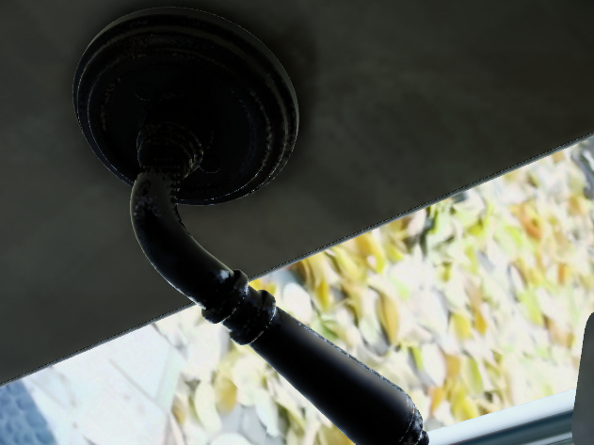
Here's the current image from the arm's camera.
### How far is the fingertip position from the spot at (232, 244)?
Distance is 24.8 centimetres.

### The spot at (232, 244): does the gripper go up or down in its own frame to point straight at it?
Go down.

